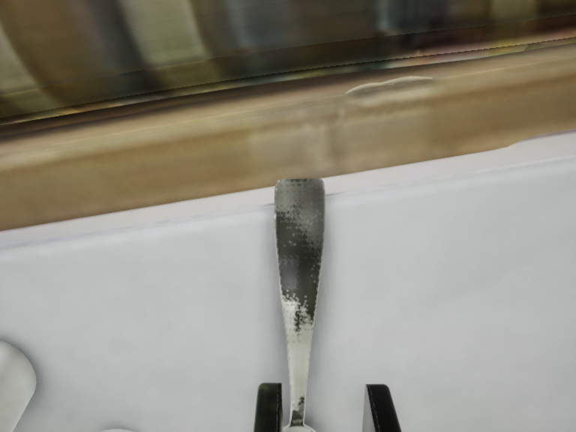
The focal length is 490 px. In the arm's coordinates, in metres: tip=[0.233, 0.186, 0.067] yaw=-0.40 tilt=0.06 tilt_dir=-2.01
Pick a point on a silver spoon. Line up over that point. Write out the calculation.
Silver spoon: at (298, 304)
Going straight down, the gripper lands at: (316, 336)
Gap right in the image ≈ -0.007 m
Gap up in the image ≈ 0.020 m
Image right, in the arm's axes = (cos(yaw), sin(yaw)) = (cos(-0.40), sin(-0.40)) = (0.921, -0.389)
Image up, in the arm's axes = (-sin(yaw), cos(yaw)) = (0.389, 0.921)
Move = gap right × image right + gap up × image up = -0.007 × (0.921, -0.389) + 0.020 × (0.389, 0.921) = (0.001, 0.021) m
New position = tip + move = (0.233, 0.186) + (0.001, 0.021) = (0.234, 0.207) m
Distance to move = √(0.001² + 0.021²) = 0.021 m
Lined up before moving (within 0.02 m)? 0.021 ≥ 0.02, so no
